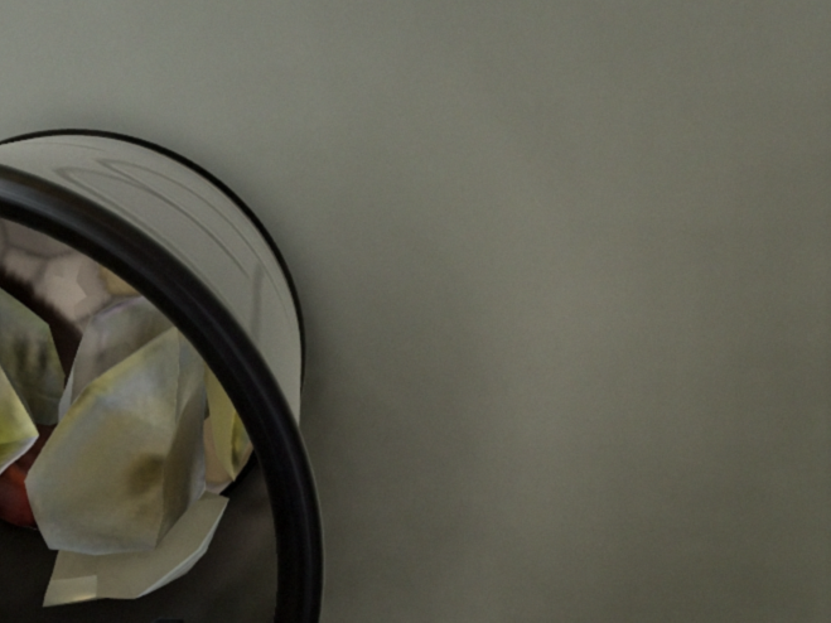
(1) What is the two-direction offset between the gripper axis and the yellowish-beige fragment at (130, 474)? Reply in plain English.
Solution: It's 3.1 centimetres left and 1.5 centimetres down.
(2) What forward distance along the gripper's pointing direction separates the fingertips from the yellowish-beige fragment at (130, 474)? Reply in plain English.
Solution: 5.7 centimetres from the fingertips.
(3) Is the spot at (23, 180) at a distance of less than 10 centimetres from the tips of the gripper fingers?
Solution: Yep.
